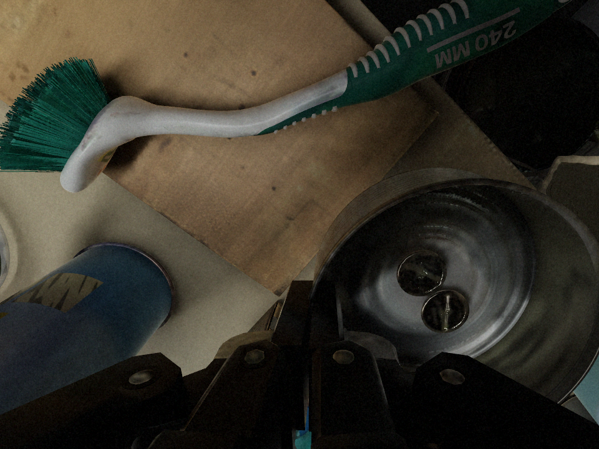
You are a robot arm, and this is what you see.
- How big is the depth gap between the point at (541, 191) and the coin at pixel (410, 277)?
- 6.4 centimetres
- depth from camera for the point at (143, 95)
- 18.2 centimetres
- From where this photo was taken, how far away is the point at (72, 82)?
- 14.8 centimetres
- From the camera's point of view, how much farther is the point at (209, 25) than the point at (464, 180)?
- 8.3 centimetres
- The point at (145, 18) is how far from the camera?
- 16.9 centimetres
